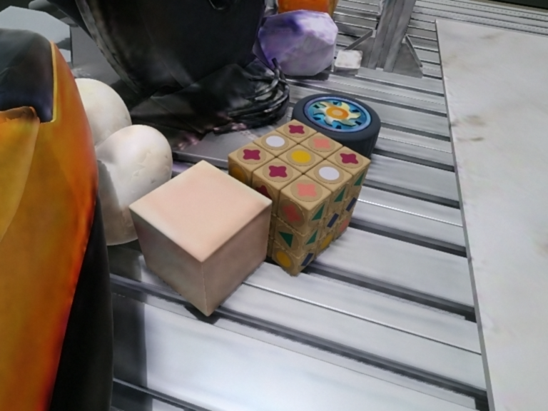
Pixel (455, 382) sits 16.1 cm from the camera.
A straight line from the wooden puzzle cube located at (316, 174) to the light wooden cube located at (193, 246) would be 6.9 cm long.
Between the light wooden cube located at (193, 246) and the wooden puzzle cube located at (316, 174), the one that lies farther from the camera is the wooden puzzle cube.
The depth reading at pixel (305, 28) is 33.3 cm.
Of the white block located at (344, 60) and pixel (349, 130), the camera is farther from the white block located at (344, 60).
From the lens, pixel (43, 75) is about 9.4 cm away.
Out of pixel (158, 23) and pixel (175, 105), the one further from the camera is pixel (175, 105).
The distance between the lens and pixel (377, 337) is 17.1 cm.
